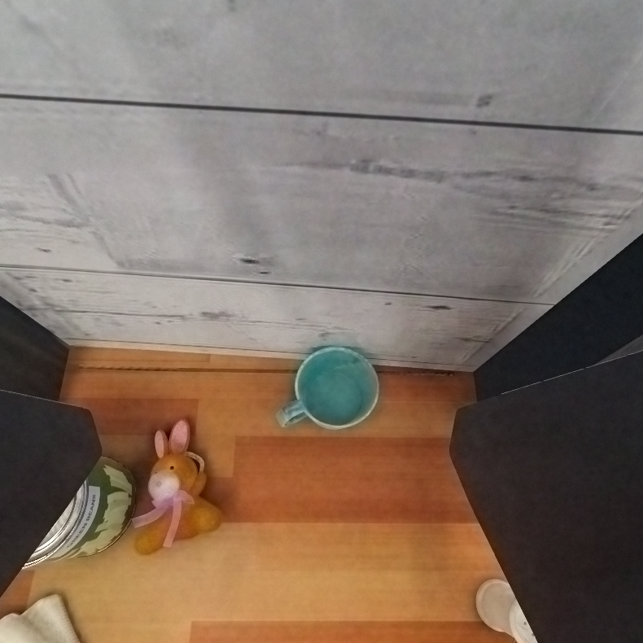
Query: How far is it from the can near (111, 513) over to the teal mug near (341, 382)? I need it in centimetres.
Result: 18.0 centimetres
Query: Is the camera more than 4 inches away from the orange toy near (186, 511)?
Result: yes
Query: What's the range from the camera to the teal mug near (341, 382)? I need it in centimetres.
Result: 32.8 centimetres
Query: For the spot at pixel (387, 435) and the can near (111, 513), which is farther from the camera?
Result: the spot at pixel (387, 435)
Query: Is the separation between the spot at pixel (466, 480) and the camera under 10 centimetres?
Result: yes
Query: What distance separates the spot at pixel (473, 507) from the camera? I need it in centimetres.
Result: 7.4 centimetres
